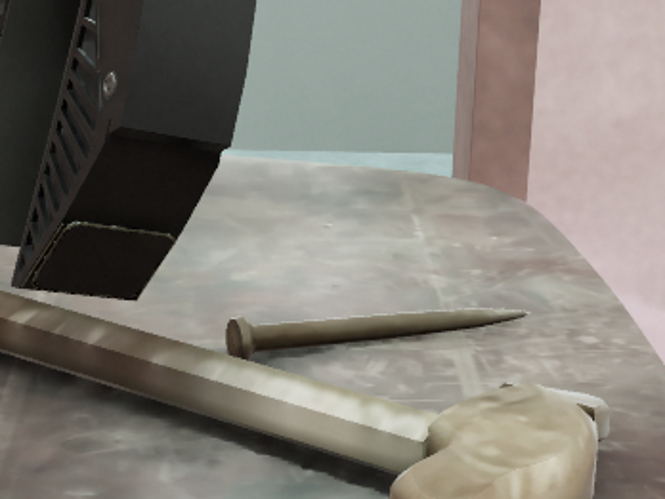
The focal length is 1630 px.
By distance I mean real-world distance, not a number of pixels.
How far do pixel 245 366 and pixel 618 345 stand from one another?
15.9 cm

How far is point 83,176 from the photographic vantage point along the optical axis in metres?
0.316

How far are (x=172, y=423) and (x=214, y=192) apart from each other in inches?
10.19

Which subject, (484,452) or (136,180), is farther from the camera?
(484,452)

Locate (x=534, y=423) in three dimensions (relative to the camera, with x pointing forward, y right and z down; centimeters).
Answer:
(46.1, 5.7, 4.9)

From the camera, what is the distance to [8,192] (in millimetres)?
369

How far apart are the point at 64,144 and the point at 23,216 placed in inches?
2.02

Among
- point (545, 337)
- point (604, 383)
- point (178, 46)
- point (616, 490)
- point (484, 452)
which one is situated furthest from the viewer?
point (545, 337)

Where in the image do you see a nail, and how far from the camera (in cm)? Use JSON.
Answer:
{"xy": [239, 331], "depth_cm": 55.9}

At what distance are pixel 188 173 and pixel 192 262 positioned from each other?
0.344 meters

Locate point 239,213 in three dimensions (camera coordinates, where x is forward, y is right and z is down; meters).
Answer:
(0.732, -0.042, -0.016)

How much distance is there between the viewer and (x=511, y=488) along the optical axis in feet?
1.403

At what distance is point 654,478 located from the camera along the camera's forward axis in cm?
48.9

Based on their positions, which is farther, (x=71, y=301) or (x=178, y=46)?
(x=71, y=301)

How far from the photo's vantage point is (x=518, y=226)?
0.726 meters

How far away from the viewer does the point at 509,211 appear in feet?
2.454

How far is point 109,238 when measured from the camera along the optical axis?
32.7cm

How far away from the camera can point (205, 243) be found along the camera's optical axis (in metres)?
0.689
